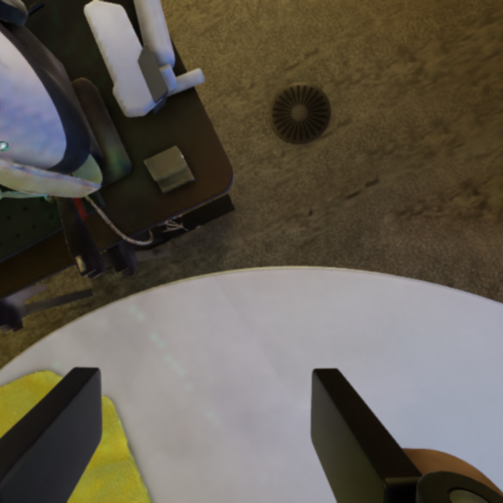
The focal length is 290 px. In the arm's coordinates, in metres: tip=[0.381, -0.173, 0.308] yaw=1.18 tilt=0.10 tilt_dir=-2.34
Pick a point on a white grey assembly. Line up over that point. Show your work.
White grey assembly: at (151, 79)
Where the gripper would land: (239, 276)
Error right in the picture: about -0.095 m
Error up in the picture: about 0.222 m
Picture right, in the arm's axes = (cos(yaw), sin(yaw)) = (cos(1.18), sin(1.18)) = (0.381, 0.925)
Picture up, in the arm's axes = (-sin(yaw), cos(yaw)) = (-0.925, 0.381)
Move = error right * picture right + error up * picture up = -0.095 * (0.381, 0.925) + 0.222 * (-0.925, 0.381) = (-0.242, -0.003) m
Goal = tip + move = (0.381, -0.173) + (-0.242, -0.003) = (0.139, -0.176) m
Distance to move = sqrt((-0.242)^2 + (-0.003)^2) = 0.242 m
Lined up to begin with (within 0.02 m)? 0.242 >= 0.02, so no
